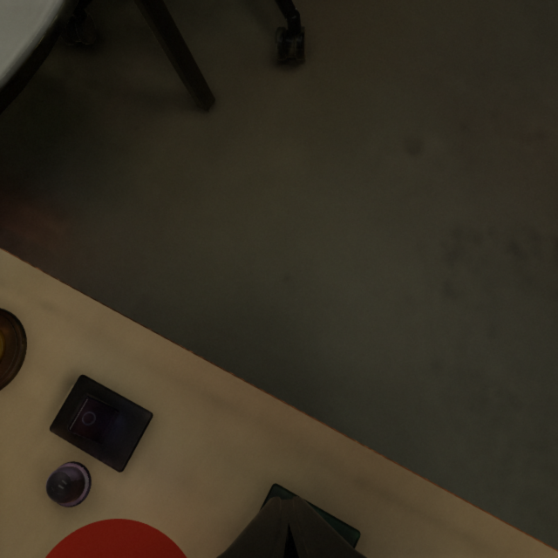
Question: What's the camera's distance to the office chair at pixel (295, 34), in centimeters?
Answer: Around 101.0 cm.

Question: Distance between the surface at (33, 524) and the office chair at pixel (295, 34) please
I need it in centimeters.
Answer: Around 101.4 cm.

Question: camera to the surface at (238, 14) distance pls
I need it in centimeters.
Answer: Around 111.3 cm.

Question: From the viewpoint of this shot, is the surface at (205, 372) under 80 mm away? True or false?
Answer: False.

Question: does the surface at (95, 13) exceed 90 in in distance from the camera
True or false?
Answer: False.

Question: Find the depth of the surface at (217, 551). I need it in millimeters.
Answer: Around 123 mm.

